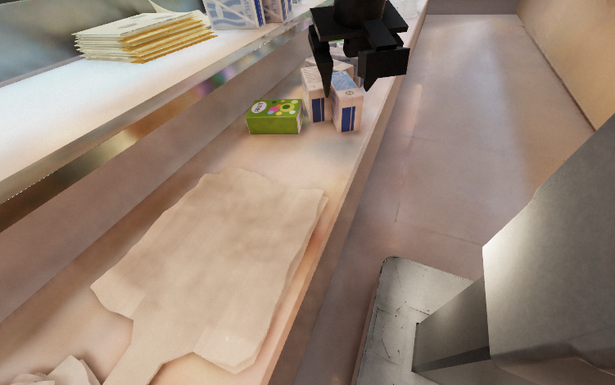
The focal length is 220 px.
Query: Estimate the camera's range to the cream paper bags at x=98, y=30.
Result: about 36.3 cm
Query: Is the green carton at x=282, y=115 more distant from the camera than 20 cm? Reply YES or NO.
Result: YES
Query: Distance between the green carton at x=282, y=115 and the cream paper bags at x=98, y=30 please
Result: about 32.6 cm
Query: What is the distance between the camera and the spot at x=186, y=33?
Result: about 40.3 cm
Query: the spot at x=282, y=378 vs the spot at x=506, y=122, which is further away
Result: the spot at x=506, y=122
